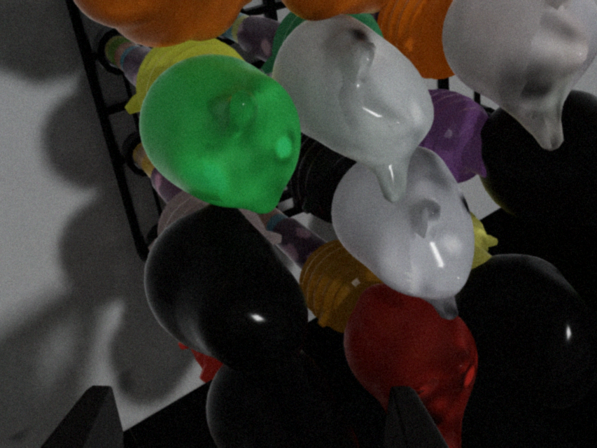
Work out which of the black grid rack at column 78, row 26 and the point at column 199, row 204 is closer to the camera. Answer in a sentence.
Comparing the black grid rack at column 78, row 26 with the point at column 199, row 204, the nearer to the camera is the point at column 199, row 204.
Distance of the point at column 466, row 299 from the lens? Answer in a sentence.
The point at column 466, row 299 lies at roughly 8.6 inches from the camera.
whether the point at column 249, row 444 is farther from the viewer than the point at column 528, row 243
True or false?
False.
